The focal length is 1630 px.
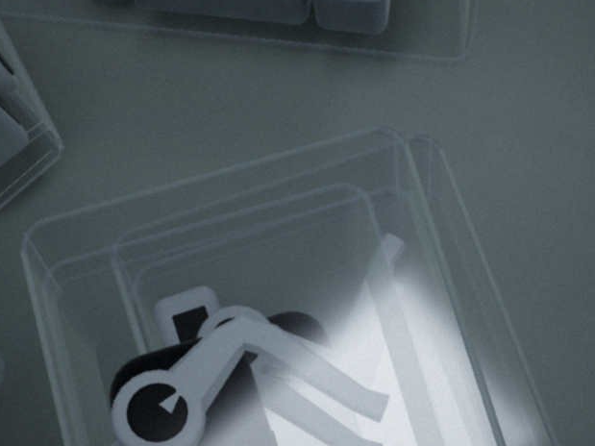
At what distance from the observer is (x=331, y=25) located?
519 mm

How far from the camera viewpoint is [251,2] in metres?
0.518

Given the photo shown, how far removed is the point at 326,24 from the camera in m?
0.519

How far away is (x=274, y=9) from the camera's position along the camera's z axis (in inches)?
20.49

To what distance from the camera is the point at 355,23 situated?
515 mm

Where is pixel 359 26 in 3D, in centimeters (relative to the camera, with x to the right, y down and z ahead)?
(2.0, -6.2, 51.7)

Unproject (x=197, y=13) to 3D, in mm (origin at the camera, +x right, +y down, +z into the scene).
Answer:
(-33, -68, 533)

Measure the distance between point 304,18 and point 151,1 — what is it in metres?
0.050

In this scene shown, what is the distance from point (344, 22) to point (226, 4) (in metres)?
0.039

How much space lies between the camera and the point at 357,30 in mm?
519

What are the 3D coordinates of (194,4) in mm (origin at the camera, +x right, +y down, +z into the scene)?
(-33, -70, 525)

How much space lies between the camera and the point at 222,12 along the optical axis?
1.732 feet

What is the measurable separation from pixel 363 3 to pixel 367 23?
0.045 ft

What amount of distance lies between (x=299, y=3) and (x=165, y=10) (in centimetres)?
4.7

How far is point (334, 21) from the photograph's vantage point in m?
0.516

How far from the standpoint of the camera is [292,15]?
0.523 m

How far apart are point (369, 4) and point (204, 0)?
5.6 centimetres

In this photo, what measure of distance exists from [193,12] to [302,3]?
0.038 meters
